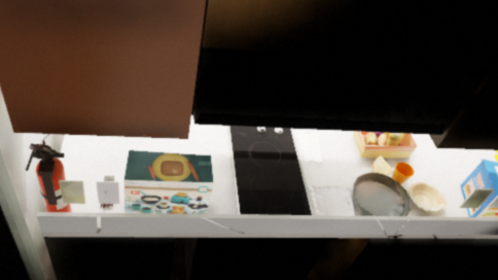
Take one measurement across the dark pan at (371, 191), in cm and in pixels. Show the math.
True size ~ 22.6 cm
Edges: (352, 194), (408, 194)
Size in pixels = 408 - 352 = 56 px
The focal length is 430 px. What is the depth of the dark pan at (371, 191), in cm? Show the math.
Depth = focal length * true size / size in pixels = 430 * 22.6 / 56 = 173.5 cm
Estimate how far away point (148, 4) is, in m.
0.888
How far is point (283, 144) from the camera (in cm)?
191.7
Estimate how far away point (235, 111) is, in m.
1.139
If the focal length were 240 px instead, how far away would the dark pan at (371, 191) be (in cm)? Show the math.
Depth = focal length * true size / size in pixels = 240 * 22.6 / 56 = 96.9 cm
